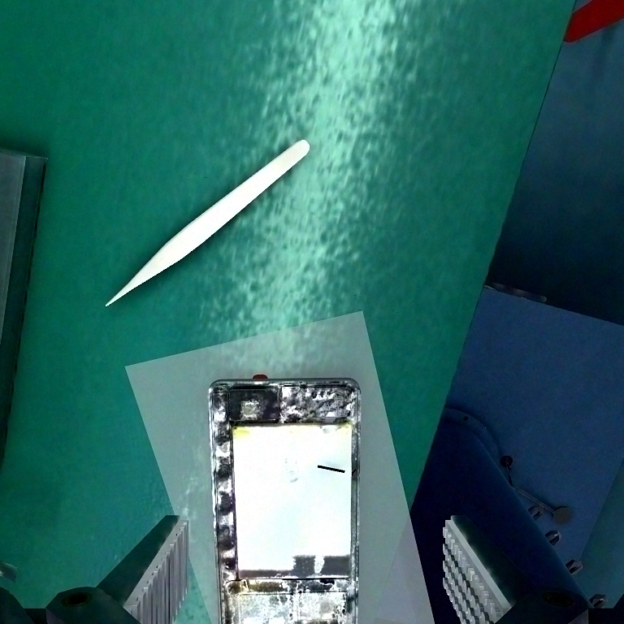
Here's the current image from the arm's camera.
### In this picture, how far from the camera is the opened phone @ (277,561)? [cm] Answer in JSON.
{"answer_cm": 29.9}

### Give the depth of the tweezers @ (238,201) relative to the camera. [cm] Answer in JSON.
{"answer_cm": 26.1}

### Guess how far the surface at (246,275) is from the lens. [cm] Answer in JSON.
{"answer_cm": 27.4}

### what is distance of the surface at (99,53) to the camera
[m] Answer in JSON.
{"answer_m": 0.250}

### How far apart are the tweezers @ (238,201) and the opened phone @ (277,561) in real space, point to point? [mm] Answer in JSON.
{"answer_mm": 186}

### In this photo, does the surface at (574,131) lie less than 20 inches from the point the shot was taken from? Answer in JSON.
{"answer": false}

